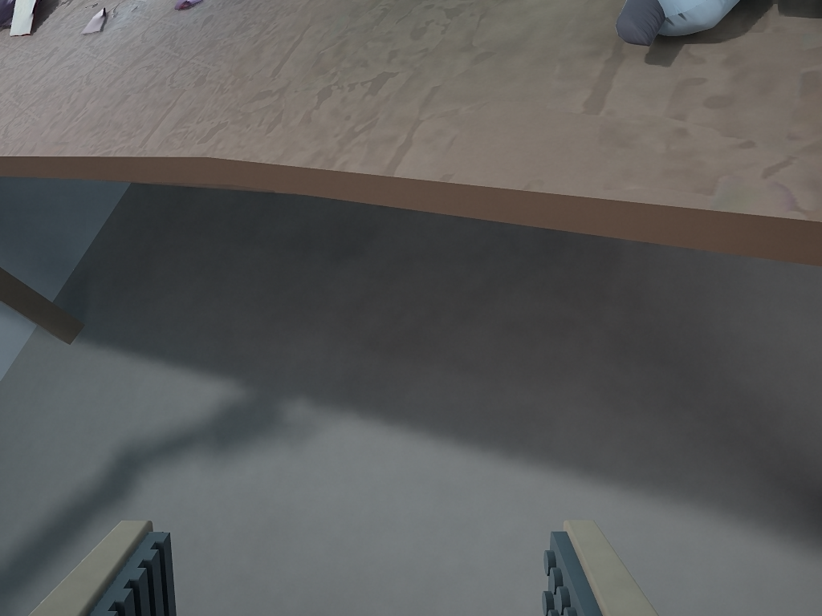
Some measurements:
The left/right gap between the gripper fingers and the spot at pixel (706,199) measures 134 mm to the right.
Lining up the fingers on the spot at pixel (545,82) means moving them 82 mm to the right and 104 mm up.
Straight-line range from the fingertips to the spot at pixel (459,119): 335 mm.
